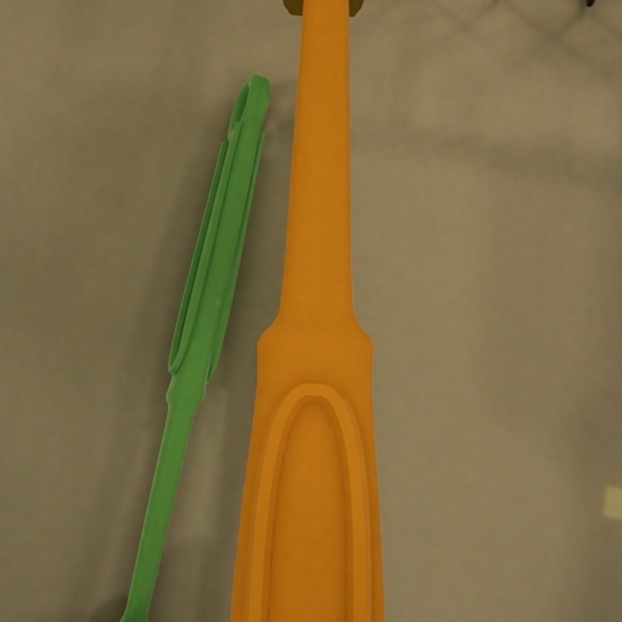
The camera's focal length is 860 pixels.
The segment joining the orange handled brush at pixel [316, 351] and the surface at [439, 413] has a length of 0.143 m.
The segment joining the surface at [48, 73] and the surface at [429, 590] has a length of 0.196 m.
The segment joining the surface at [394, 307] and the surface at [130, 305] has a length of 0.076 m.
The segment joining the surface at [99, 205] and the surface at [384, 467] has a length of 0.116 m.
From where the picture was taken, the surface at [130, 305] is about 0.249 m away.
